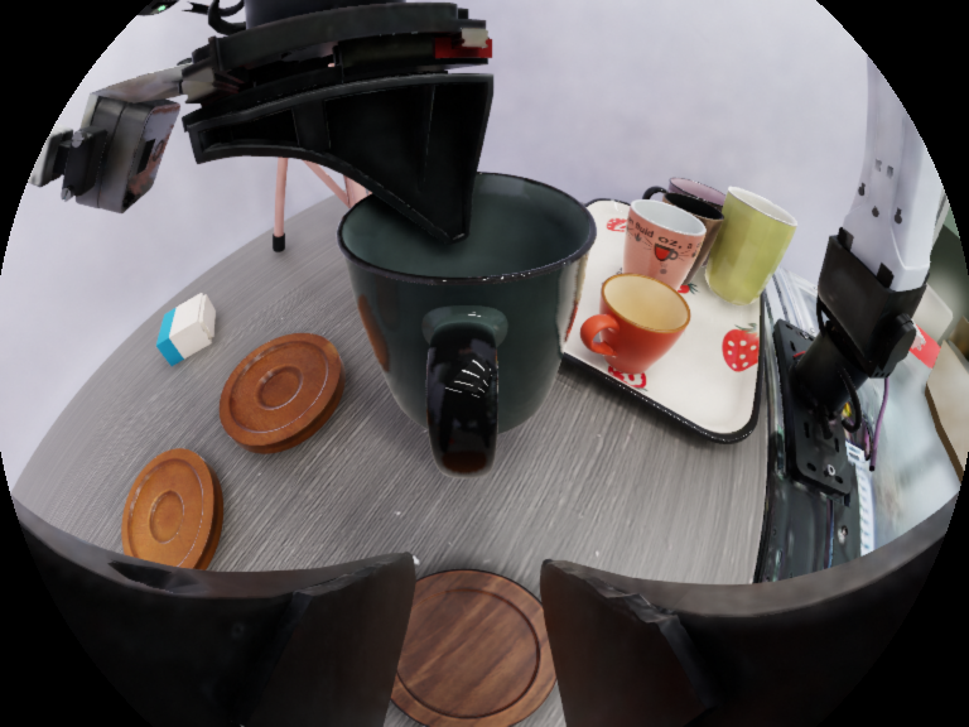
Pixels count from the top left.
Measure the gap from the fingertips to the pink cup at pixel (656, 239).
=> 0.246 m.
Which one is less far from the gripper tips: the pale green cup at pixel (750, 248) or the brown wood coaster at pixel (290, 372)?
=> The brown wood coaster.
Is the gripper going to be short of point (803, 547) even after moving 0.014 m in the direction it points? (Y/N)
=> Y.
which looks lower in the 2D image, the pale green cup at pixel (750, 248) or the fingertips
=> The fingertips.
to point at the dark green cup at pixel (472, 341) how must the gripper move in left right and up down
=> 0.000 m to the left and 0.053 m up.
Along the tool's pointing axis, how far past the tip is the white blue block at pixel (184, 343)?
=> 0.184 m.
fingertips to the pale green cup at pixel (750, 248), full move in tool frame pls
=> 0.257 m to the right, 0.106 m up and 0.203 m forward.
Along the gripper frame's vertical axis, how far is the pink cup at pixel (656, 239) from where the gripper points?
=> 0.096 m up.
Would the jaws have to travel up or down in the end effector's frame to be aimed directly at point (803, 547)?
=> Down.
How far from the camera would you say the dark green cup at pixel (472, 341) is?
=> 0.074 m.
